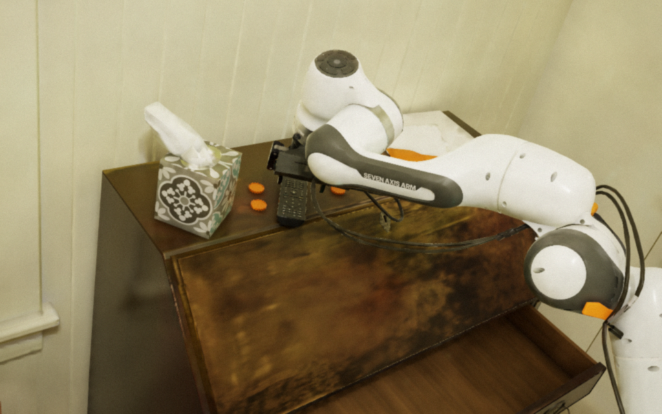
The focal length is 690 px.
At what distance from the camera does the patterned tissue box @ x=201, y=203 appear? (Unit: m)
1.22 m
dist the patterned tissue box @ x=201, y=203 to the white tissue @ x=180, y=140? (Unit: m)
0.12 m
please estimate depth for point x=455, y=335
(Unit: m)
1.57 m
What distance is there between point x=512, y=255 and point x=584, y=130? (Unit: m)
0.63 m
When you look at this picture and think about how far things are from the camera, which would you say is nearer, point x=541, y=44 or the white tissue @ x=180, y=140?
the white tissue @ x=180, y=140
how far apart point x=141, y=105 and point x=455, y=335
(Unit: m)
0.84 m
